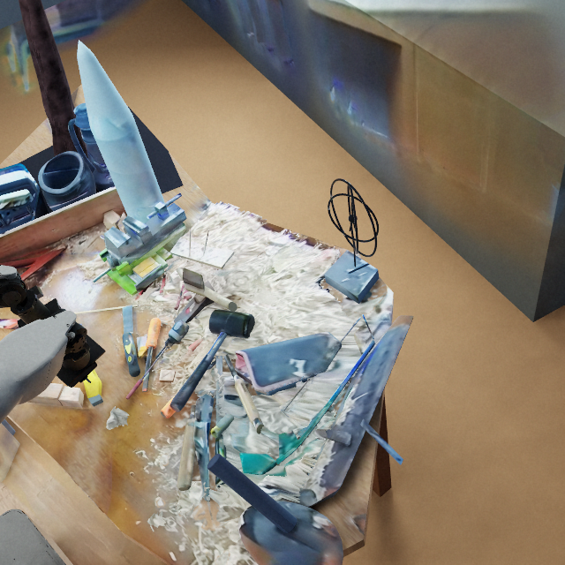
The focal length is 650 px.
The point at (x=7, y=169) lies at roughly 1.90 meters from the camera.
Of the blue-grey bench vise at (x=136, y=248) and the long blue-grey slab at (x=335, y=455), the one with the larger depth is the blue-grey bench vise.
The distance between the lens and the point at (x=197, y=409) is 1.39 meters.
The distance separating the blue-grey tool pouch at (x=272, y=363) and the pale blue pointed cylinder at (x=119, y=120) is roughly 0.70 meters.
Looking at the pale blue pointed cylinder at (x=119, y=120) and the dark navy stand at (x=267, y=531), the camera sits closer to the dark navy stand.
